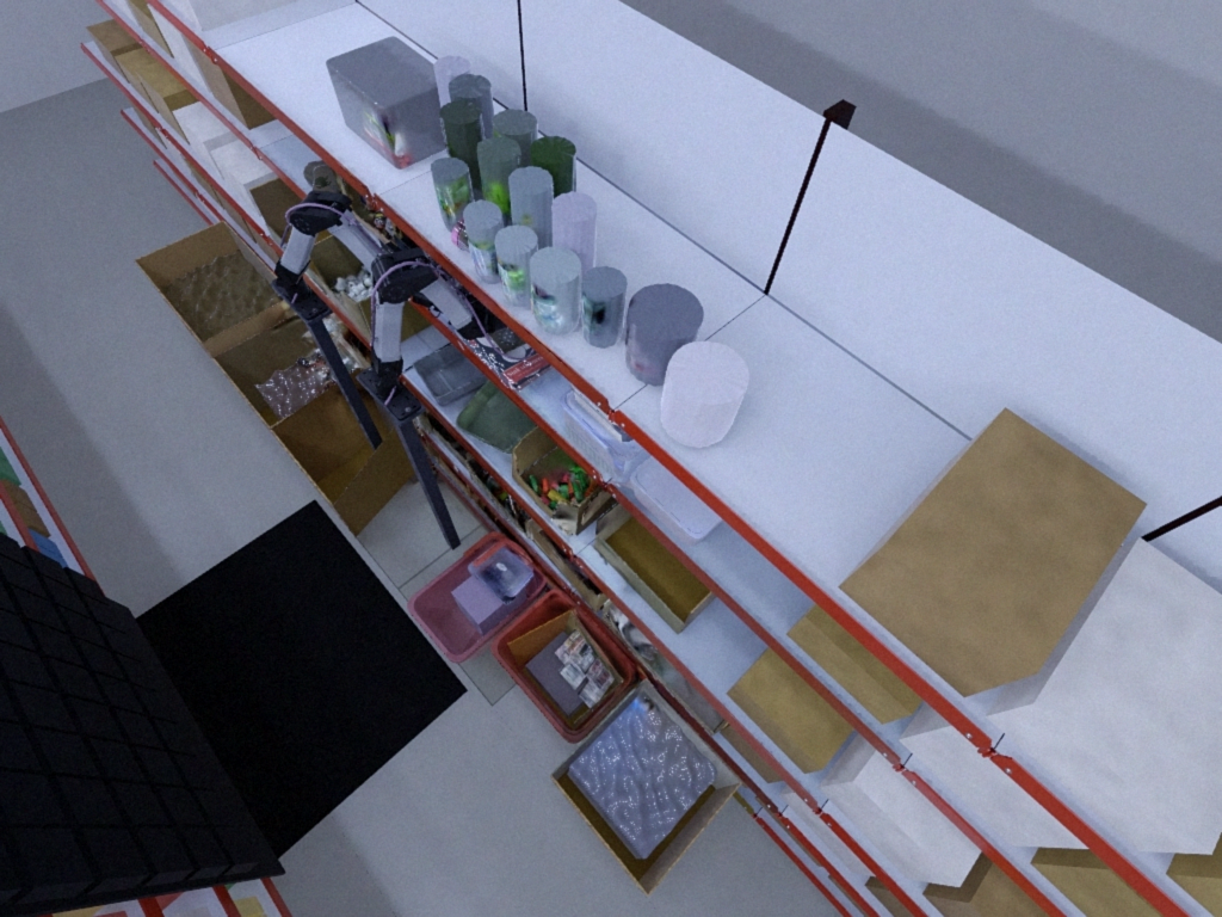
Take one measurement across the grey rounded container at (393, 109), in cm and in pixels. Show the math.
Physical size ~ 33.1 cm
Edge pixels: (372, 43), (412, 164)
Size in pixels = sqrt((412 - 372)**2 + (164 - 43)**2) = 127 px
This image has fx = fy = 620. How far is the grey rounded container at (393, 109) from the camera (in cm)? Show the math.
Depth = focal length * physical size / size in pixels = 620 * 33.1 / 127 = 161.6 cm
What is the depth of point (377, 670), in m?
2.311
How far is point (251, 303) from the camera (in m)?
2.779
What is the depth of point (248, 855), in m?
1.767
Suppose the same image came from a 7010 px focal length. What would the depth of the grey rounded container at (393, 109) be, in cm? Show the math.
Depth = focal length * physical size / size in pixels = 7010 * 33.1 / 127 = 1827.0 cm
